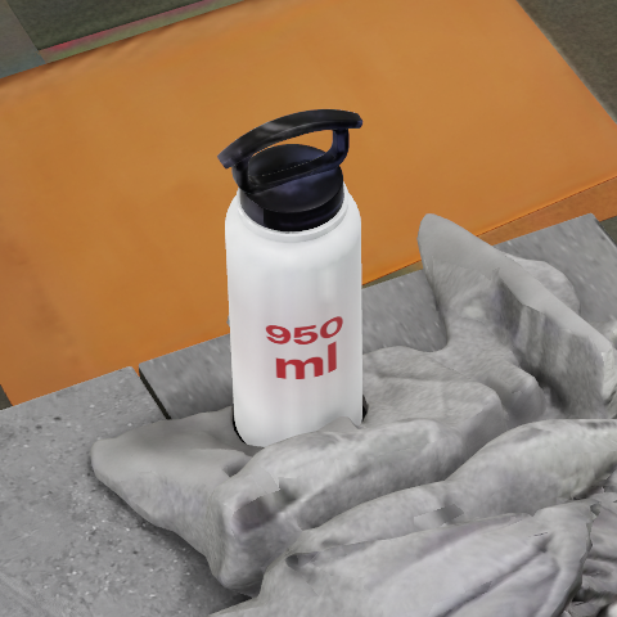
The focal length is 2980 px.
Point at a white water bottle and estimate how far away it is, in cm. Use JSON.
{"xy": [279, 283], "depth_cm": 196.5}
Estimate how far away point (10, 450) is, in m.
2.106
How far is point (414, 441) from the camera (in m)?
2.001
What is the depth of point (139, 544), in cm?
204.5
